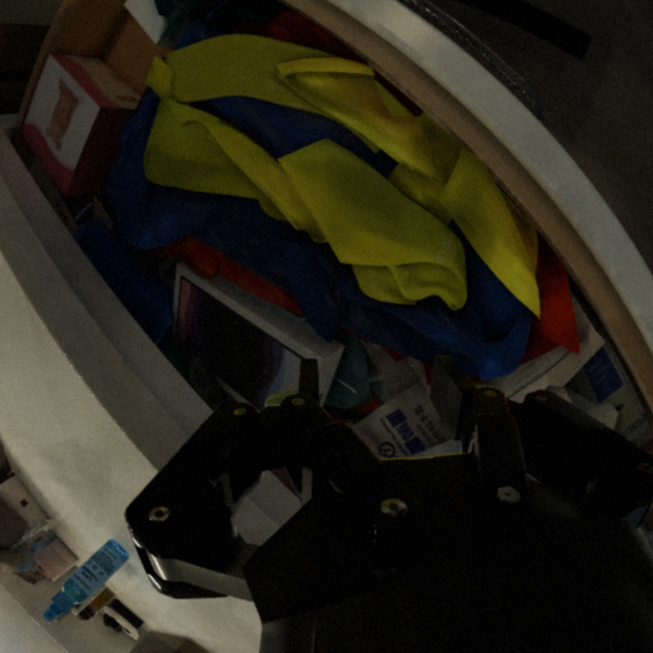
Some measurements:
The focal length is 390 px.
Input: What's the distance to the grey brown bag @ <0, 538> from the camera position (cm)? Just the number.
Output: 35.5
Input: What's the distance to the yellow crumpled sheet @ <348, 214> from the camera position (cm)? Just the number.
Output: 23.5
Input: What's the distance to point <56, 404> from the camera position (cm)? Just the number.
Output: 25.7
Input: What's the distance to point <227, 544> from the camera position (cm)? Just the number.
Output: 7.2
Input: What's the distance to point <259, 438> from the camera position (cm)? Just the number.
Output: 11.3
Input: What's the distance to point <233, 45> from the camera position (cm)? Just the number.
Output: 21.3
